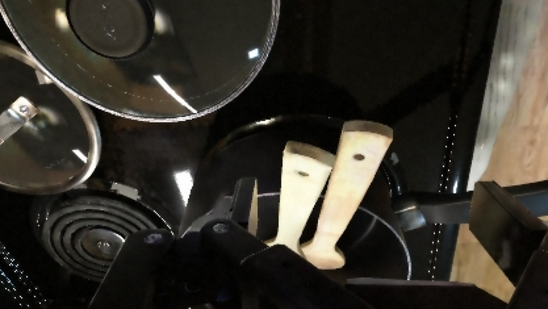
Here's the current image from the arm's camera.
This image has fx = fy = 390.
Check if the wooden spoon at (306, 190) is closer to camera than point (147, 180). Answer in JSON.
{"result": true}
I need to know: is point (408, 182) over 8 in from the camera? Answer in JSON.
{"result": true}
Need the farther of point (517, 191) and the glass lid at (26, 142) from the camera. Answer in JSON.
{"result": "glass lid at (26, 142)"}
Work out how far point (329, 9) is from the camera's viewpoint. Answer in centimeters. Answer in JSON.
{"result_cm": 30.4}
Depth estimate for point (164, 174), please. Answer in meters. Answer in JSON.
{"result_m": 0.407}
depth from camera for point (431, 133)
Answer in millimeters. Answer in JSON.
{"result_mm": 369}
